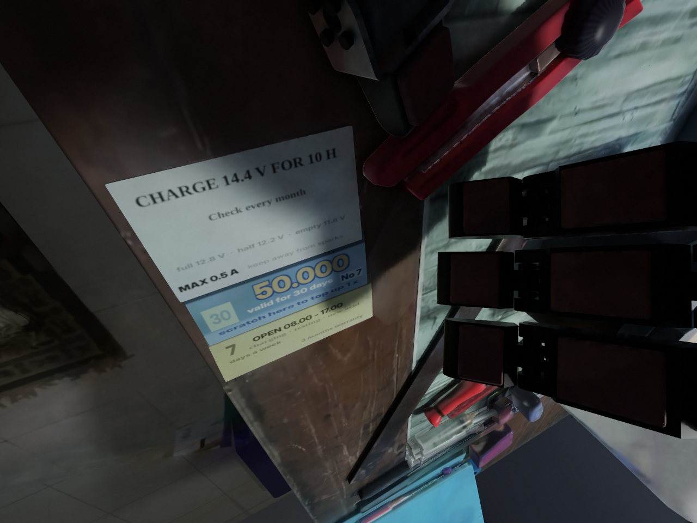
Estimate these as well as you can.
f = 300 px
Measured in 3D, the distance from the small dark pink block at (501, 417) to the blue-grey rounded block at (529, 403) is 41 millimetres.
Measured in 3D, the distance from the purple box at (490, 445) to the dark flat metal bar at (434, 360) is 313 millimetres.
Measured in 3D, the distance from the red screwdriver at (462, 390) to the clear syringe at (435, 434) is 84 millimetres.
